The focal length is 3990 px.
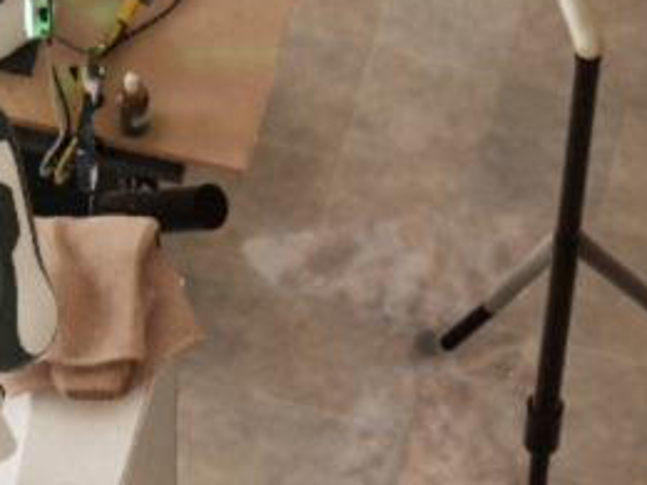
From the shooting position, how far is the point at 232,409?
4.938 meters

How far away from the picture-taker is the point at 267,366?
195.37 inches

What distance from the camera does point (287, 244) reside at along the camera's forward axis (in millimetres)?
5028

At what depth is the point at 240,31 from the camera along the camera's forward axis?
421.7 centimetres

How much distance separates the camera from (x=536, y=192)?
5070mm

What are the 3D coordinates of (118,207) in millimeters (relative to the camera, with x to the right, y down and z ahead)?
(-228, -39, 4444)

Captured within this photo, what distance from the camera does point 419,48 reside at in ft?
16.875

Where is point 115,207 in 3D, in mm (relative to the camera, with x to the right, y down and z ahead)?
(-231, -39, 4447)

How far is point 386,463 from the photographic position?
491.8 cm

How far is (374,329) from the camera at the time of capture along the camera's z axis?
4.987 metres

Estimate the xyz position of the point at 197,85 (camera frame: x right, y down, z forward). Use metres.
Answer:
(-0.132, -0.164, 4.191)

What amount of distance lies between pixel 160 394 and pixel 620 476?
0.955 metres

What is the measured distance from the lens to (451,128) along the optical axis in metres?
5.101
